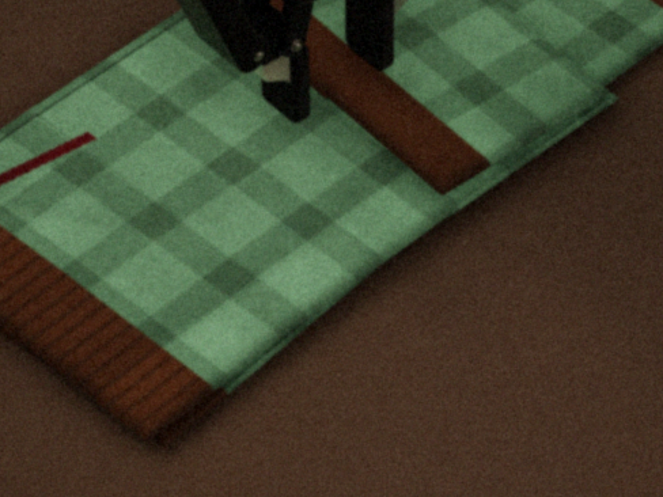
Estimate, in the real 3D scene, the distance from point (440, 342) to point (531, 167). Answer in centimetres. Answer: approx. 9.6 centimetres
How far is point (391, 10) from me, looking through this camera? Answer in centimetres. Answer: approx. 116.4 centimetres
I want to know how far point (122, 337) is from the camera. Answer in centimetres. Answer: approx. 111.9 centimetres
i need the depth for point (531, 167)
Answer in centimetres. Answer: approx. 118.9 centimetres
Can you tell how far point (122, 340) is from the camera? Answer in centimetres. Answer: approx. 111.8 centimetres
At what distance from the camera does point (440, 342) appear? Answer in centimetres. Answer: approx. 112.9 centimetres
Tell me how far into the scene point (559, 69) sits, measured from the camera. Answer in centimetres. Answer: approx. 120.6 centimetres
